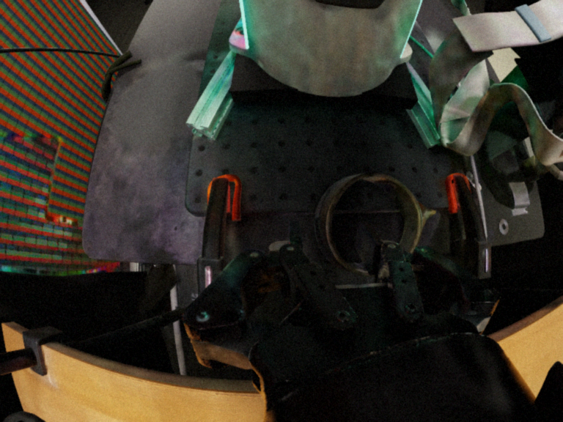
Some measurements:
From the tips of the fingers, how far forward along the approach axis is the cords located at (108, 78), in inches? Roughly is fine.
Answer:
Approx. 6 inches
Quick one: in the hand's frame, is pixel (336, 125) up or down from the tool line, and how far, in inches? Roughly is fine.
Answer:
3 inches up
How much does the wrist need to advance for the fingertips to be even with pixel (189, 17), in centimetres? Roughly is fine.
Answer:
Approx. 22 centimetres
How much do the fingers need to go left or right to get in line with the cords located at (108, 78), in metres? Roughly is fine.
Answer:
0.28 metres left
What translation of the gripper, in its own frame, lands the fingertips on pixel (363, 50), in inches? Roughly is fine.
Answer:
1 inch right, 5 inches up and 1 inch forward
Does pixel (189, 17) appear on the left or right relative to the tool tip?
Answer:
Left
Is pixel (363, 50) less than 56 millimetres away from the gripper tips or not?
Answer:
No
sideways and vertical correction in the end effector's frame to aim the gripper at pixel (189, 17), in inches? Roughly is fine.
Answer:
7 inches left and 10 inches up
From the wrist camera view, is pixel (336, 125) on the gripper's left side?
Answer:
No
